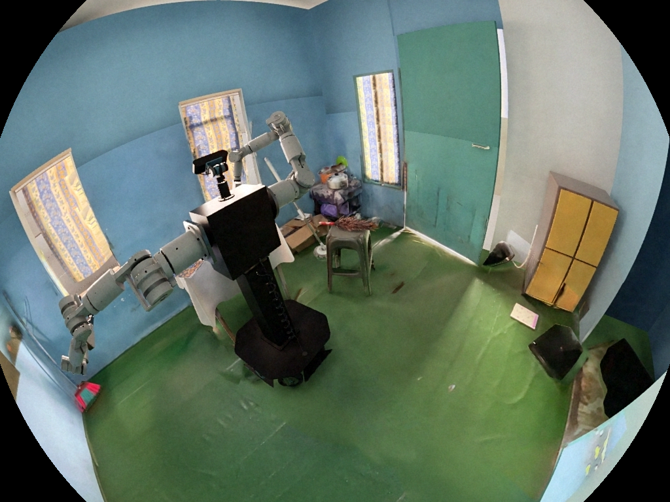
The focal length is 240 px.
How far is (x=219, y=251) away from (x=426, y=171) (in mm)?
1890

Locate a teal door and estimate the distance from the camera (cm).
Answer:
[439, 78], 144.8 cm

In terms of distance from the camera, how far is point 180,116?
4.669ft

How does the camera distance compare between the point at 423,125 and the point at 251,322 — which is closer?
the point at 251,322

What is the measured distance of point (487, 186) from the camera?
155.4 centimetres

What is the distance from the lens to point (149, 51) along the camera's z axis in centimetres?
99.2

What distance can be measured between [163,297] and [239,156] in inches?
35.26

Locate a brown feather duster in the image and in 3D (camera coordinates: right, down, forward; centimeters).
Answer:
[342,222], at (5.5, -20.6, 175.9)

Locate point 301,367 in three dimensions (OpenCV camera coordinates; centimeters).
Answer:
(-17.1, 58.9, 113.2)

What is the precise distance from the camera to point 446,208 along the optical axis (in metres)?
2.003

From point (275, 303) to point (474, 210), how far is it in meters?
1.654

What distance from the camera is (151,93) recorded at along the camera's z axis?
3.846ft

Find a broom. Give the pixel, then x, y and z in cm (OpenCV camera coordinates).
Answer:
(97,387), at (-199.4, 115.2, 110.2)

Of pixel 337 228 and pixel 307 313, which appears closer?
pixel 307 313

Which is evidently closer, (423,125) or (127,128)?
(127,128)

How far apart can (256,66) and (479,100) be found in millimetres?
1911

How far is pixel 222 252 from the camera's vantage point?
0.824m

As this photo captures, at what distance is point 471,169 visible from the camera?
5.305 feet

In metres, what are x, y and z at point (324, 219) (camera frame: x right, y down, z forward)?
(-0.117, -0.337, 2.627)

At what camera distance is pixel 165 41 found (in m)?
1.043

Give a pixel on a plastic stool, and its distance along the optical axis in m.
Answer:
(362, 242), 1.678 m
